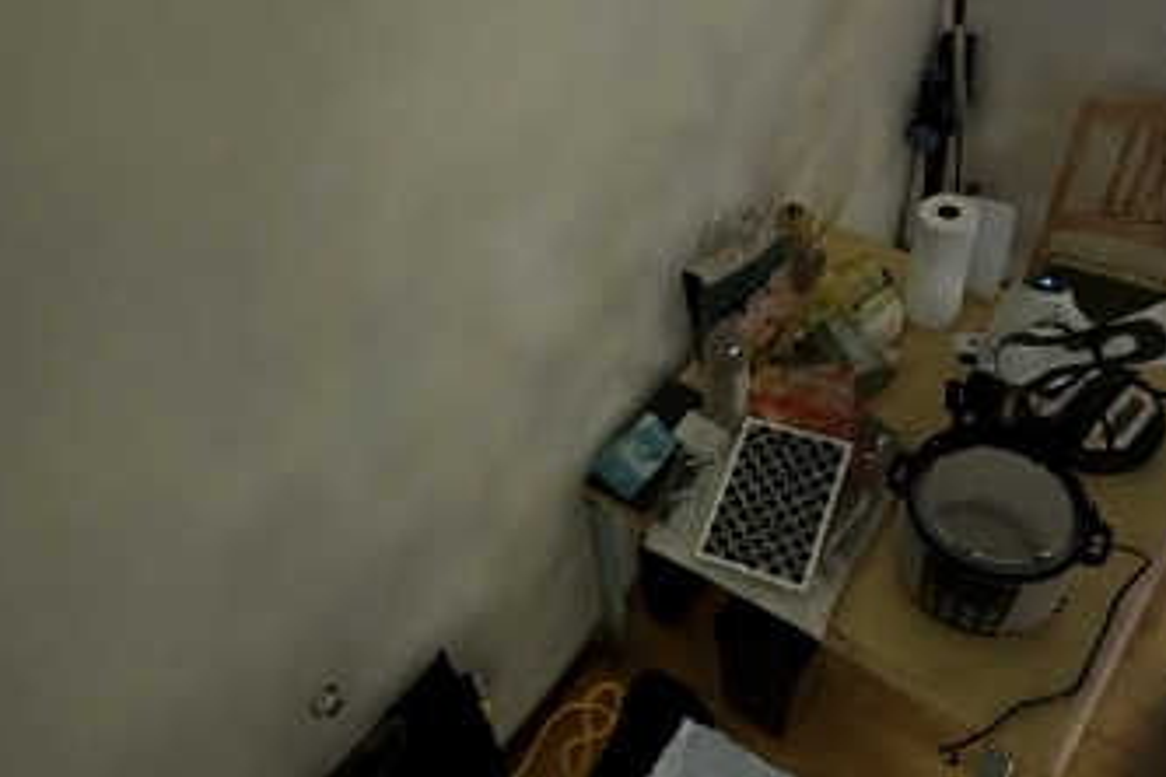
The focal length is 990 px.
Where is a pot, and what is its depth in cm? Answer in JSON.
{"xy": [1003, 516], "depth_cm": 167.9}
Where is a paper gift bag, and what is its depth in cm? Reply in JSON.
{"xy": [740, 295], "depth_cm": 195.9}
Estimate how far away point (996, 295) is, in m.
2.082
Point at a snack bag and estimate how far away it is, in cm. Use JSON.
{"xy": [835, 369], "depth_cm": 196.3}
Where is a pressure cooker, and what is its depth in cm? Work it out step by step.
Location: (971, 593)
Edges: (900, 580), (1074, 474)
Apparent size = sqrt((1074 - 900)**2 + (580 - 474)**2) = 204 px
Real size ~ 31.5 cm
Depth = focal length * real size / apparent size = 990 * 31.5 / 204 = 152.9 cm
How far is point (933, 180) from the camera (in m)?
2.683
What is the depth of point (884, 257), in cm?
220.9
